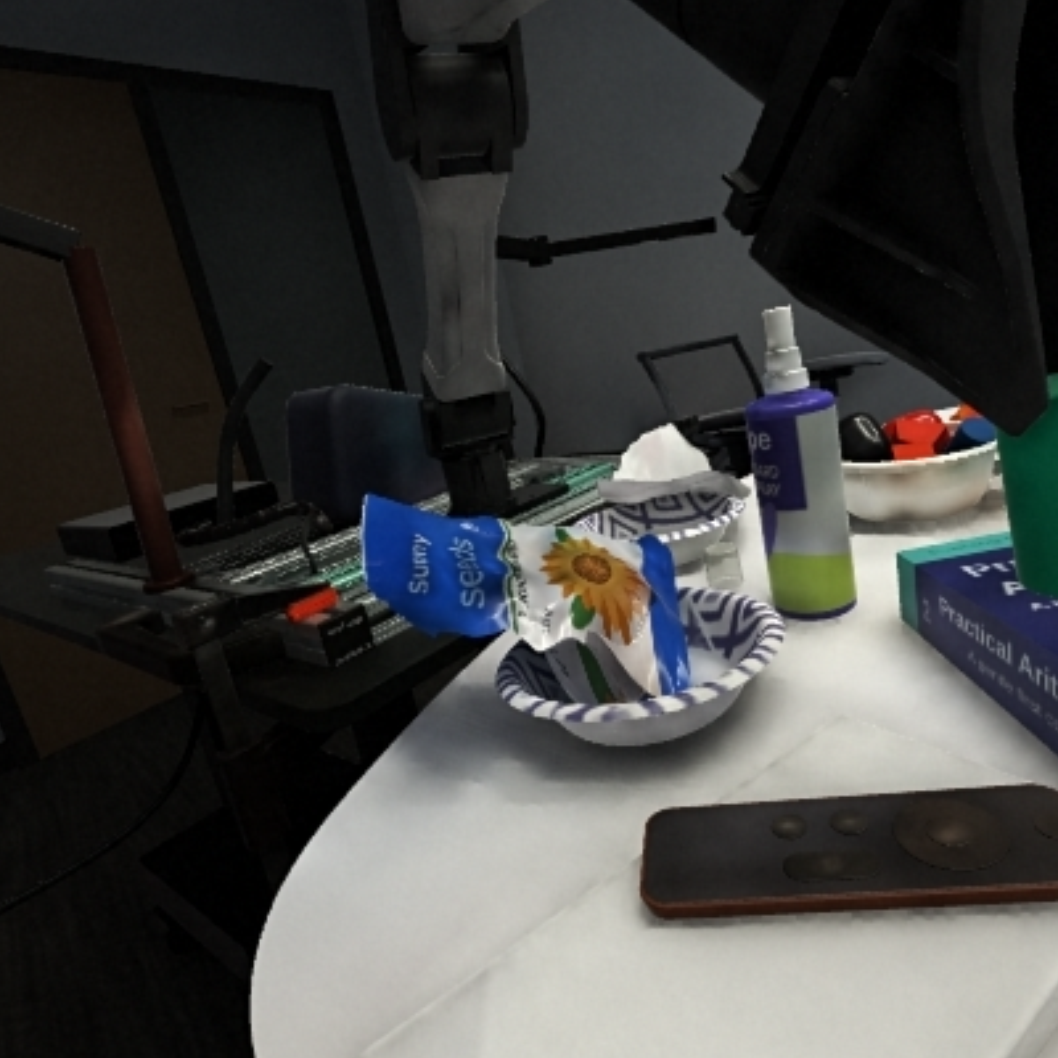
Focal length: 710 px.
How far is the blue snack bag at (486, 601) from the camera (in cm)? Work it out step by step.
Actual span ≈ 16.3 cm
Opposite edges: (365, 584), (684, 629)
Apparent span = √((684 − 365)² + (629 − 584)²) = 322 px
Depth = focal length × actual span / apparent span = 710 × 16.3 / 322 = 35.9 cm
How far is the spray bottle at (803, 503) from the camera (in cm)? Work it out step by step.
Actual span ≈ 13.9 cm
Opposite edges: (787, 391), (820, 621)
Apparent span = √((820 − 787)² + (621 − 391)²) = 232 px
Depth = focal length × actual span / apparent span = 710 × 13.9 / 232 = 42.5 cm
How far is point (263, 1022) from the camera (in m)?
0.232
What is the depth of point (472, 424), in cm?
65.9
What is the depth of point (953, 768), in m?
0.266
